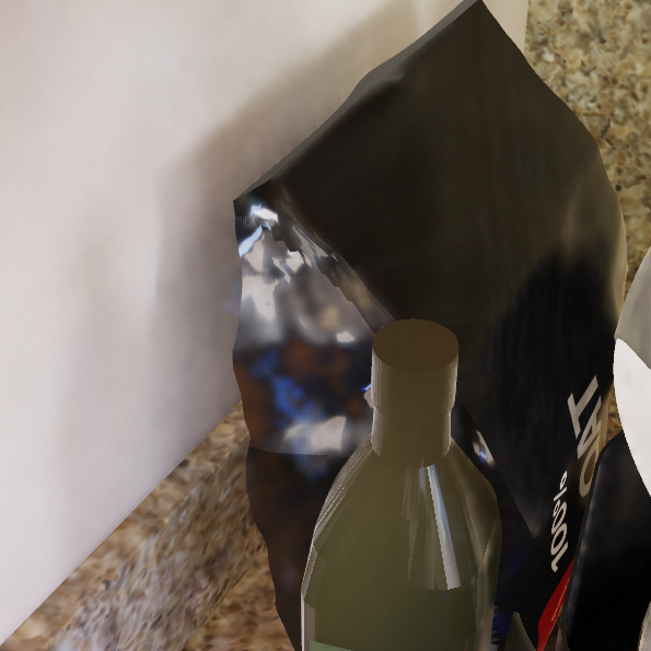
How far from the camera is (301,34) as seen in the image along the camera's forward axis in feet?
2.294

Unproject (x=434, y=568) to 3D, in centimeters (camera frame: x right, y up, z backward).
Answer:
(4.2, -9.4, -51.9)

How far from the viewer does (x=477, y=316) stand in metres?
0.636

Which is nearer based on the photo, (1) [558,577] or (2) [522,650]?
(2) [522,650]

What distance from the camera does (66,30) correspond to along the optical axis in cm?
53.3

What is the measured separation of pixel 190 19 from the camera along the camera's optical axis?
0.607m

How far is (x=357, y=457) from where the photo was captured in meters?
0.531

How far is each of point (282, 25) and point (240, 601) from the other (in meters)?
0.336

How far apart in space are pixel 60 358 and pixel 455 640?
0.705 feet

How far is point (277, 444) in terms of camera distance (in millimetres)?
648

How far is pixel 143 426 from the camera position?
686 mm

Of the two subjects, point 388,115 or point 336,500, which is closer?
point 336,500

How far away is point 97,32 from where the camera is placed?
1.809 feet

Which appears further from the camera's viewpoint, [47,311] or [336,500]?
[47,311]

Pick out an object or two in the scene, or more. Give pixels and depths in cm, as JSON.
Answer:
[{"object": "bottle", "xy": [409, 371], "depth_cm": 48.3}]

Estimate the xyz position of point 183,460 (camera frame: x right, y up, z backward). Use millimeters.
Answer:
(-78, -74, -733)

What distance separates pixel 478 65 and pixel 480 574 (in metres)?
0.323

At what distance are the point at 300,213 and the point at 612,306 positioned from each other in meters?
0.211
